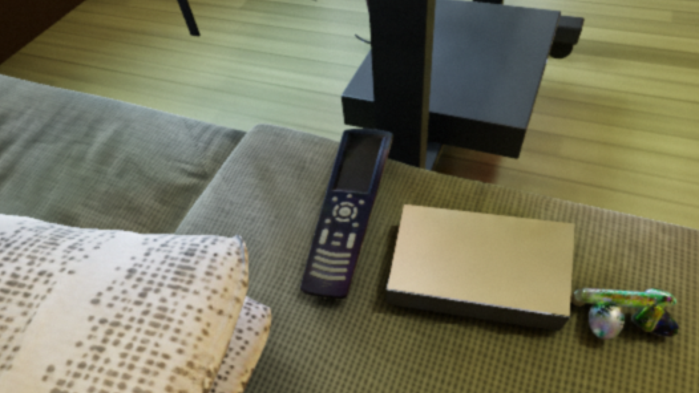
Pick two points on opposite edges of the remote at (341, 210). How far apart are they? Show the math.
True span ≈ 5.7 cm
Edge pixels: (321, 205), (369, 219)
Span in pixels = √((369 - 321)² + (219 - 205)²) = 50 px
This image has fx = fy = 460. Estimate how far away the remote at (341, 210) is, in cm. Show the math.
Distance = focal length × true span / span in pixels = 460 × 5.7 / 50 = 52.4 cm
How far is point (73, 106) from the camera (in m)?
0.732
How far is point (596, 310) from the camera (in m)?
0.429
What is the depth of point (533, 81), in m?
1.083
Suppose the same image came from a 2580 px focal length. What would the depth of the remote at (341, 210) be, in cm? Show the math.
Distance = focal length × true span / span in pixels = 2580 × 5.7 / 50 = 294.1 cm
